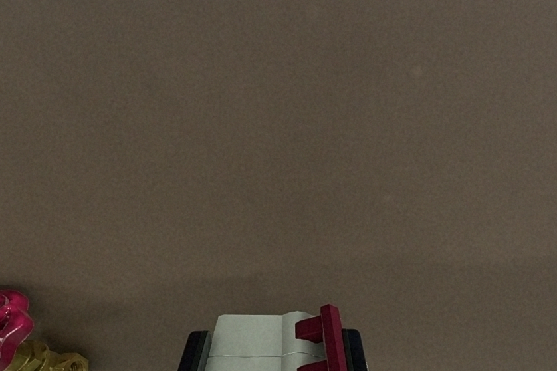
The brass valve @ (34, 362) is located 6 in from the end effector's fingertips.
